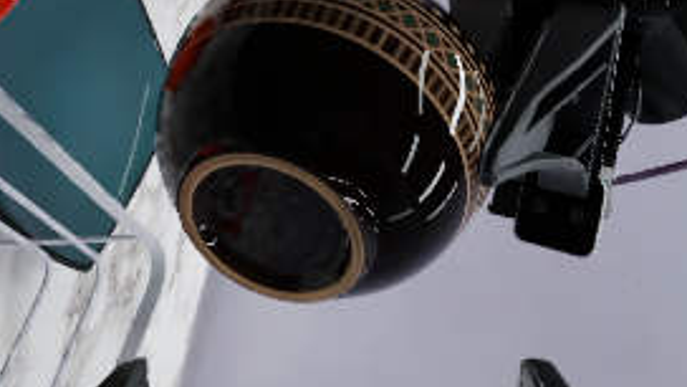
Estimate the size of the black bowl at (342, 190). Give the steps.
True size ≈ 9.7 cm
Opposite edges: (199, 252), (444, 7)
Size in pixels = √((444 - 199)² + (252 - 7)²) = 346 px
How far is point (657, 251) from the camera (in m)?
0.644
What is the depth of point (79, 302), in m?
0.434
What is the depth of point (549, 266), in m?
0.648
